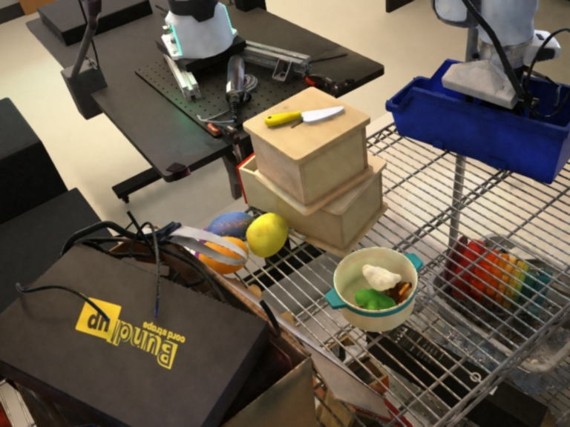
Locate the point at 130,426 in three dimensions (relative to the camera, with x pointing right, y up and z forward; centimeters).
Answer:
(-13.4, -18.5, 47.1)

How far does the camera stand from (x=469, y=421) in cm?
140.5

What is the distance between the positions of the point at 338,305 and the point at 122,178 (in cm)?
185.7

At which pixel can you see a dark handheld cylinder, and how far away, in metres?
(234, 82), 1.261 metres

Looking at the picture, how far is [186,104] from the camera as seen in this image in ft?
4.26

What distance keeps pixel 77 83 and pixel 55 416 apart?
0.99 metres

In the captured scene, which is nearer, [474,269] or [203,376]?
[203,376]

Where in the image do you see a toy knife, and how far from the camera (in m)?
(308, 117), 0.852 m

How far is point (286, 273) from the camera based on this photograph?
1777 mm

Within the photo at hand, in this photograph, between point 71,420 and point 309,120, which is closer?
point 71,420

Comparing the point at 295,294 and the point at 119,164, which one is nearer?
the point at 295,294

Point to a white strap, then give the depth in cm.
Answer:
(190,234), 67.8 cm

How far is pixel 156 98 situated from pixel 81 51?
26.1cm

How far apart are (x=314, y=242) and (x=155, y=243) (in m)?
0.40

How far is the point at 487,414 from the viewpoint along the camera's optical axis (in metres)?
1.22

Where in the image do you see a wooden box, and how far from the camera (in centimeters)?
[283, 159], 83.7 centimeters

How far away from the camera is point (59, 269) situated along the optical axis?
613 millimetres

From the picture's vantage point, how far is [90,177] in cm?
247.3

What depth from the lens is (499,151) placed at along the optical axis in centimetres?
100.9

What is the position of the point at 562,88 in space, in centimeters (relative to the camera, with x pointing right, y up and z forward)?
(49.7, 22.4, 97.2)

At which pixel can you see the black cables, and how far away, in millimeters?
[159,236], 675 millimeters

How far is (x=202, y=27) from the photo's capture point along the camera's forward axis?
1.30m
